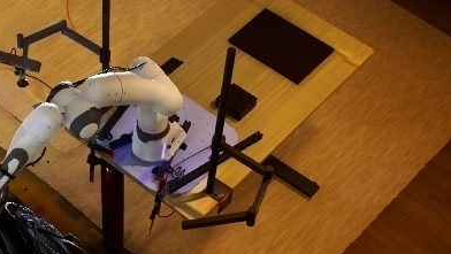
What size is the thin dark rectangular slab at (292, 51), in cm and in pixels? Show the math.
Real span ≈ 37.4 cm
Edge pixels: (246, 23), (317, 67)
Span in pixels = √((317 - 246)² + (67 - 23)²) = 84 px
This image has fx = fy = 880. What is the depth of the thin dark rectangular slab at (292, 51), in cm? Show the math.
Distance = focal length · real span / span in pixels = 880 · 37.4 / 84 = 391.8 cm
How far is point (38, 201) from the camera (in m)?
4.316
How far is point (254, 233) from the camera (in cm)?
426.3
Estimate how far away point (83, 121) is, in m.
2.851
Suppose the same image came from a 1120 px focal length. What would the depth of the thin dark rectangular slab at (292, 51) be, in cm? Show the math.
Distance = focal length · real span / span in pixels = 1120 · 37.4 / 84 = 498.7 cm
